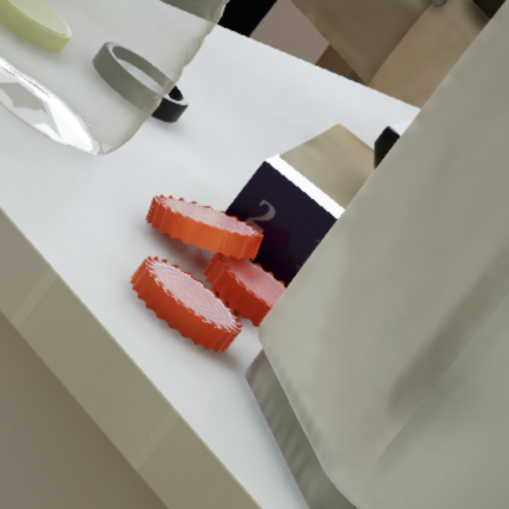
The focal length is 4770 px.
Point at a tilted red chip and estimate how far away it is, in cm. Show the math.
Location: (197, 219)
Edges: (150, 208), (259, 246)
Size in pixels = sqrt((259 - 150)**2 + (246 - 208)**2) = 115 px
True size ~ 3.2 cm
Distance = focal length * true size / size in pixels = 4770 * 3.2 / 115 = 132.7 cm
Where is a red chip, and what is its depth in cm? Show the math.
Location: (212, 311)
Edges: (138, 267), (232, 340)
Size in pixels = sqrt((232 - 138)**2 + (340 - 267)**2) = 119 px
True size ~ 3.2 cm
Distance = focal length * true size / size in pixels = 4770 * 3.2 / 119 = 128.3 cm
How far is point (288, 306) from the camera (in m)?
1.253
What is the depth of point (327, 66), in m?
3.401
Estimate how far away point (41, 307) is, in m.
1.239
